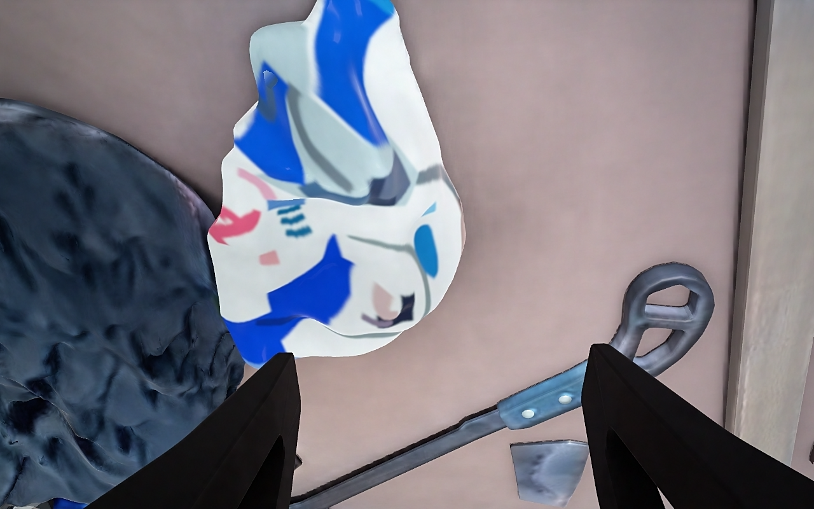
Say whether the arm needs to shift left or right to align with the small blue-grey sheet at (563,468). right
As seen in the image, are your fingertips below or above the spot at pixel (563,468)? Above
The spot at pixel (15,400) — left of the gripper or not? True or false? True
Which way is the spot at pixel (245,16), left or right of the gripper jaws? left
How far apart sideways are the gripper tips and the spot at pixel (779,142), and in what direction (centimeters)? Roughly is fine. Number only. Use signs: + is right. +12
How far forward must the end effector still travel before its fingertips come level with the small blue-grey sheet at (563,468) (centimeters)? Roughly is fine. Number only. 14
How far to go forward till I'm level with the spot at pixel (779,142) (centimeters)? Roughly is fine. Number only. 11
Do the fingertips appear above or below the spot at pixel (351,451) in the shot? Above
